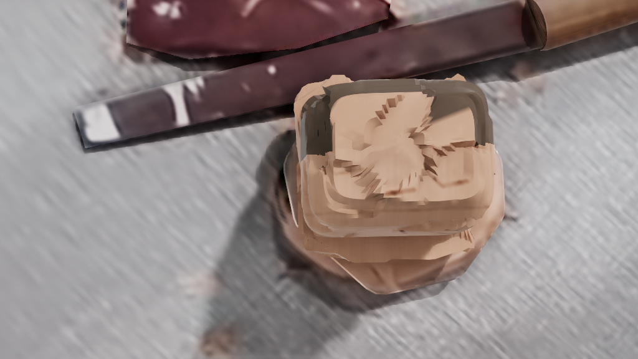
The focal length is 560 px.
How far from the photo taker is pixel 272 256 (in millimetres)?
253

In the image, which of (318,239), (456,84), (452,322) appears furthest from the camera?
(452,322)

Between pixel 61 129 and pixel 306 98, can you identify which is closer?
pixel 306 98

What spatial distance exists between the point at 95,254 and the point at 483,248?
0.572 feet

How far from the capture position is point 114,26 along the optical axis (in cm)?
26.1

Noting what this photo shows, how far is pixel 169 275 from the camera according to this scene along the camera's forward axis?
253mm

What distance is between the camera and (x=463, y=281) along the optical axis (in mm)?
251

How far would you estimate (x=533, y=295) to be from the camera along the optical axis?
25.0cm

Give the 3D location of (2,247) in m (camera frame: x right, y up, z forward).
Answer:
(-0.143, -0.031, 0.255)

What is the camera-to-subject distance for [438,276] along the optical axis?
237mm

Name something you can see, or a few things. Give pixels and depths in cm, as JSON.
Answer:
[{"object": "tan carved block", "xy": [394, 191], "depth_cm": 15.4}, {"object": "long chisel", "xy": [489, 37], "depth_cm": 24.4}]

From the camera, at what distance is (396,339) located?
0.249 m

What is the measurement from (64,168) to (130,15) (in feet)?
0.251

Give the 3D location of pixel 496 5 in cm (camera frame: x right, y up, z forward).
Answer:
(7.7, 7.6, 24.4)

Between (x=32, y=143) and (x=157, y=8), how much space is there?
0.084 m

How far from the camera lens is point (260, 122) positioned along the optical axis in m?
0.257

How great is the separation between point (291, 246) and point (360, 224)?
9.2 centimetres

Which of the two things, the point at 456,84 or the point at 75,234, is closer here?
the point at 456,84
